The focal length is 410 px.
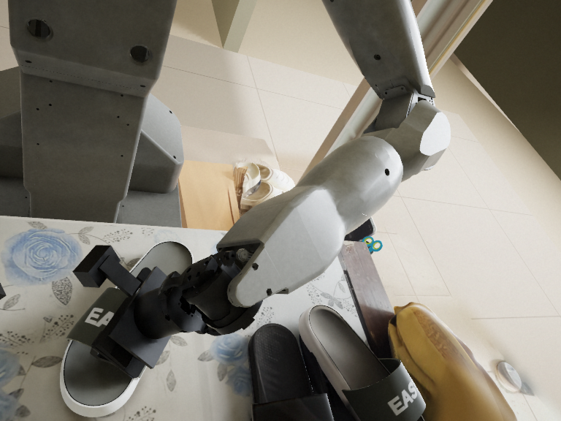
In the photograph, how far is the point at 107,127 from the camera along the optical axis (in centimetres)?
71.4

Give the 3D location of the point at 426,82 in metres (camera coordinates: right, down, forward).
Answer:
(0.232, -0.202, 0.654)

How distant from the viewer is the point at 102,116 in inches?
27.34

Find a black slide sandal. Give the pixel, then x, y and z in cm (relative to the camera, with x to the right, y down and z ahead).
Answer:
[277,367], at (-0.4, 24.7, 65.1)

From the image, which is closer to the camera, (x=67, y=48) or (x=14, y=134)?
(x=67, y=48)

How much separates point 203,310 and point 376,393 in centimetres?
34.7

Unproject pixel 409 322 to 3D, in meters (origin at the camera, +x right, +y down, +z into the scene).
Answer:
(0.225, 0.196, 0.721)

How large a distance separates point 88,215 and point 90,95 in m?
0.31

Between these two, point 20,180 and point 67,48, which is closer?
point 67,48

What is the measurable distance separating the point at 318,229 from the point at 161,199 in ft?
2.41

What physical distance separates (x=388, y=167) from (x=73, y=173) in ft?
1.90

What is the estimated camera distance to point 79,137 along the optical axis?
71.8 centimetres

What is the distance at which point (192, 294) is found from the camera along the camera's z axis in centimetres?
39.8

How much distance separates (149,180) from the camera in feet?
3.49

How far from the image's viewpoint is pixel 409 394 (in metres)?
0.63

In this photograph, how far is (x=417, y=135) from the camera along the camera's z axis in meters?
0.60

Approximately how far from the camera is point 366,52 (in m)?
0.64
